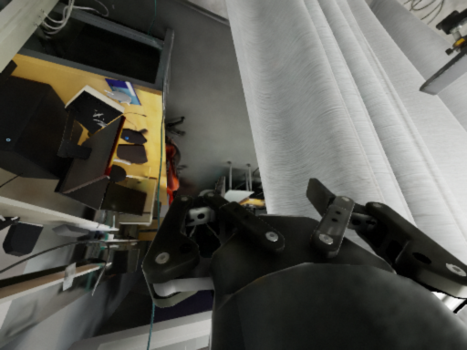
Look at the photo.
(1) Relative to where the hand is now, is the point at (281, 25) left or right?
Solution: Right
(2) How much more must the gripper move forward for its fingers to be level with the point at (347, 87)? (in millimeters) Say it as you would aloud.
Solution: One hundred eighty-five millimetres
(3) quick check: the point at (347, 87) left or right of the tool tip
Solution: Right
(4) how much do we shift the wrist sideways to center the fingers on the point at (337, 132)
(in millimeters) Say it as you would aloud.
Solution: Right by one hundred thirteen millimetres
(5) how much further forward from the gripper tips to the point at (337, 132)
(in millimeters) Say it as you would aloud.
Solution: Seventy-eight millimetres
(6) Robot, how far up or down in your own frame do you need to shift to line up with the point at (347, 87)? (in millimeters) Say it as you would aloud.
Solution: Up by one hundred eight millimetres
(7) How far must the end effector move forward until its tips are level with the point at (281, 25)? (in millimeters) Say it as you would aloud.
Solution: Three hundred forty-one millimetres
